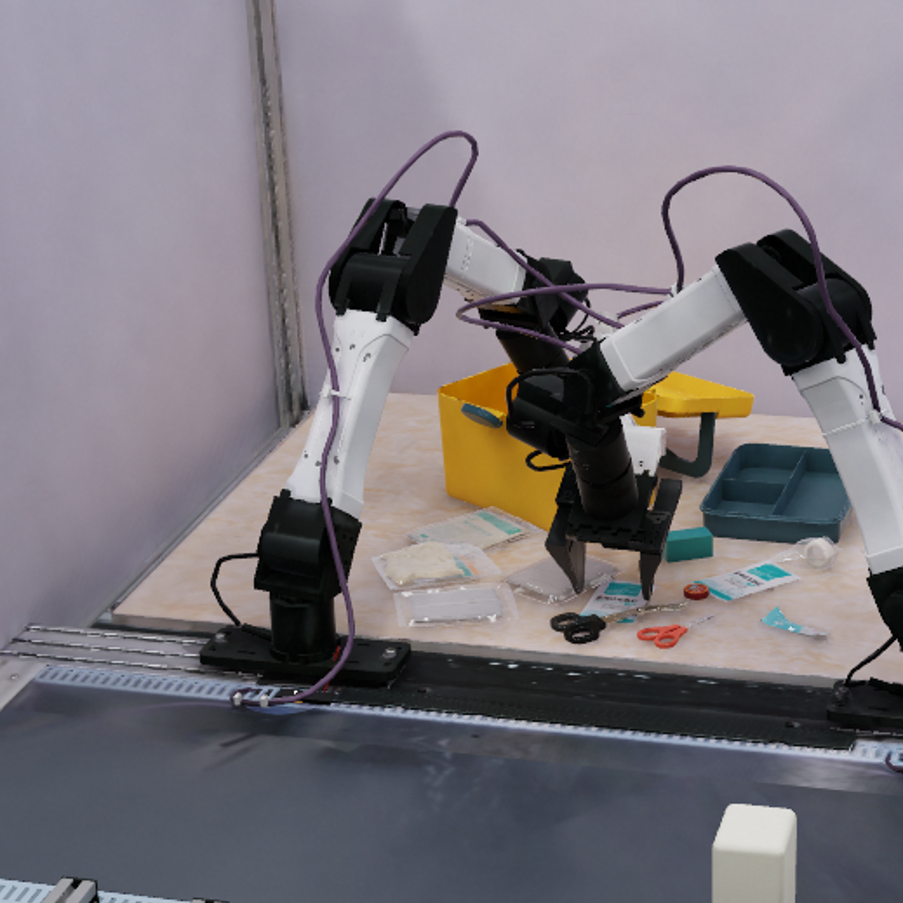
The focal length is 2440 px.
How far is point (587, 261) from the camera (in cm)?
298.7
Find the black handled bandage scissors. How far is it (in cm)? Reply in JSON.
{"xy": [585, 625], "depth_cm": 243.2}
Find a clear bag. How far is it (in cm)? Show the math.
Location: (421, 564)
Edges: (377, 570), (486, 556)
Size in the image = √((486 - 377)² + (570 - 556)²) = 110 px
Physical size ≈ 11.7 cm
Depth = focal length × physical size / size in the image = 2440 × 11.7 / 110 = 259.5 cm
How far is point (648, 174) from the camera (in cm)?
292.1
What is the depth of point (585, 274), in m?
2.99
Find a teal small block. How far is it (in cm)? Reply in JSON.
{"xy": [679, 550], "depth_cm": 258.2}
